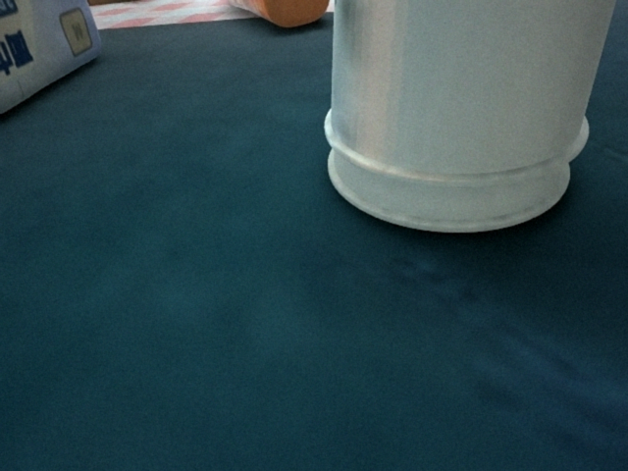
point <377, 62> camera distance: 79mm
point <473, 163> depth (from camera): 82mm
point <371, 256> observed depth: 91mm
